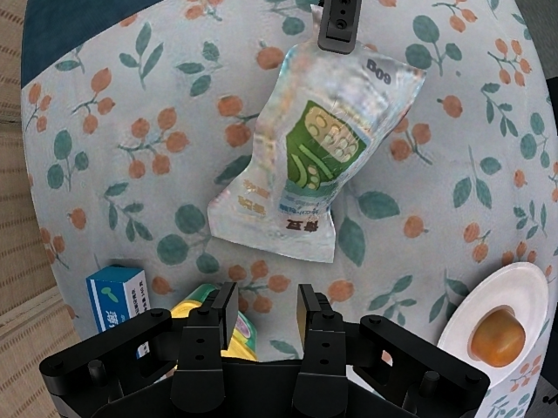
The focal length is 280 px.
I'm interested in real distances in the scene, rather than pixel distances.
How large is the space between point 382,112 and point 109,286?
27.7 cm

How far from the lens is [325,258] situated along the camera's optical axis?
0.850 feet

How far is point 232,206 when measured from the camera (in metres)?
0.231

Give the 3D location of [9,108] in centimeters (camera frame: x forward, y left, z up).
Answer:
(43.2, 65.6, 24.5)

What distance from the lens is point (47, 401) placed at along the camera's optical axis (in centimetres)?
44.2

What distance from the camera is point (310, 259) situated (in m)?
0.260

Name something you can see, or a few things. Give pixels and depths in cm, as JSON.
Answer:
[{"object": "amber jelly", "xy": [488, 345], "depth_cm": 24.3}]

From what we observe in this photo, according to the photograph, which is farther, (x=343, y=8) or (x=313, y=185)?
(x=313, y=185)

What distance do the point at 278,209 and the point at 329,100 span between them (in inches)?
3.62

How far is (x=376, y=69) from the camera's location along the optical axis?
0.159 m

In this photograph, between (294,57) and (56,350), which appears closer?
(294,57)

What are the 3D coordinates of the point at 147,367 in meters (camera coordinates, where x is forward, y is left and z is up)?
(0.090, 0.051, -0.062)

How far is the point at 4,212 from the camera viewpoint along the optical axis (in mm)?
463

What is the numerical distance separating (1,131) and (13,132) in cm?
4.4

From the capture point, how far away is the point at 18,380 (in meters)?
0.383

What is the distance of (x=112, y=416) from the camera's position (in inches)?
1.78

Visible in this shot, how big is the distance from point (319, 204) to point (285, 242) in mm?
55

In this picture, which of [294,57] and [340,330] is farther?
[294,57]
